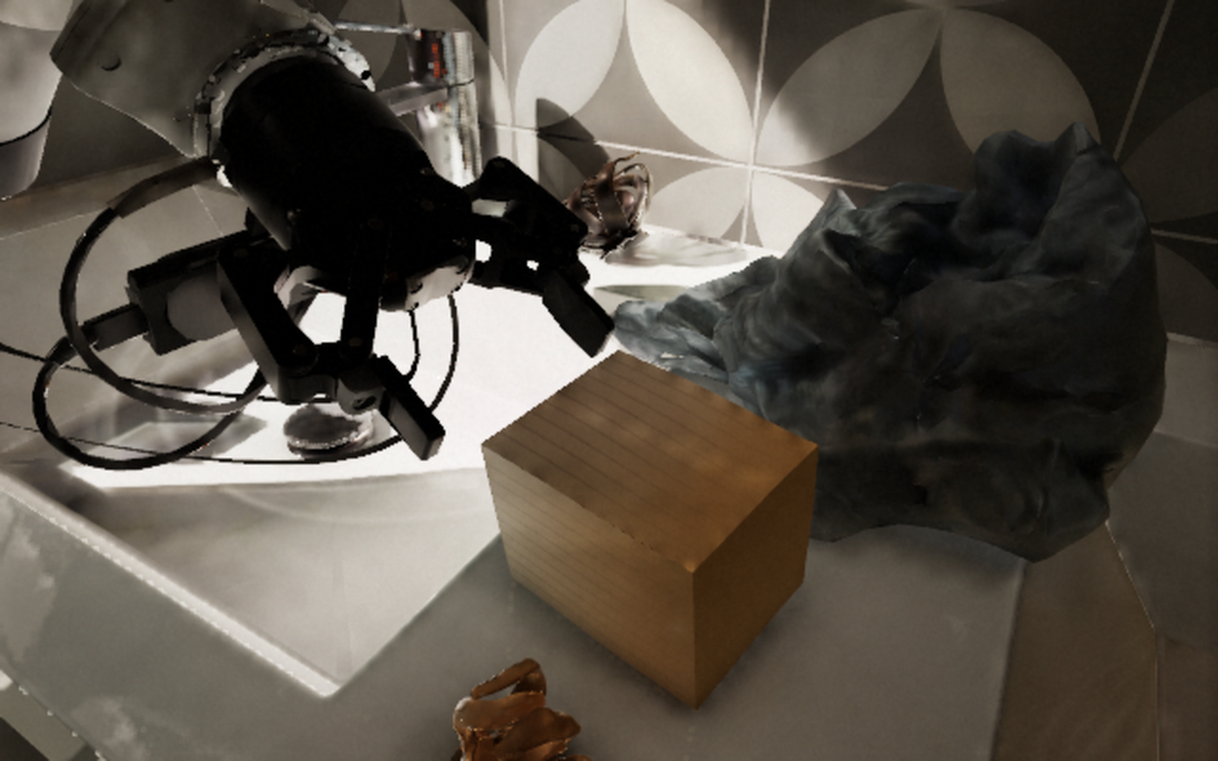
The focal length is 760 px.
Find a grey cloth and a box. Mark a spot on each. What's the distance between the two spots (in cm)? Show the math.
Grey cloth: pixel (1013, 373), depth ≈ 30.4 cm
Box: pixel (682, 526), depth ≈ 22.2 cm
Difference in the image plane ≈ 14.8 cm
Depth difference = 30.4 − 22.2 = 8.2 cm
Distance = √(difference in the image plane² + depth difference²) = √(14.8² + 8.2²) = 16.9 cm
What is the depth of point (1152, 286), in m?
0.285
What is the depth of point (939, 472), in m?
0.303
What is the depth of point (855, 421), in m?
0.293
